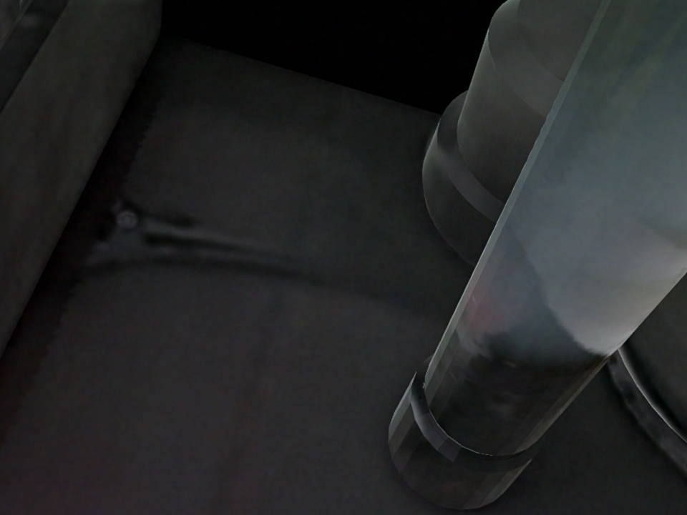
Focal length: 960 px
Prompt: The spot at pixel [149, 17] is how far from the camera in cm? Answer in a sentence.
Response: The depth is 22.4 cm.

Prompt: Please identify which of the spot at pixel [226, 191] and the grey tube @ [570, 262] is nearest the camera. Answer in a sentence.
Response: That would be the grey tube @ [570, 262].

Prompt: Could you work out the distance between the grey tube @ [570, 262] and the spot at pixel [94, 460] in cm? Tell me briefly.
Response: ~9.4 cm

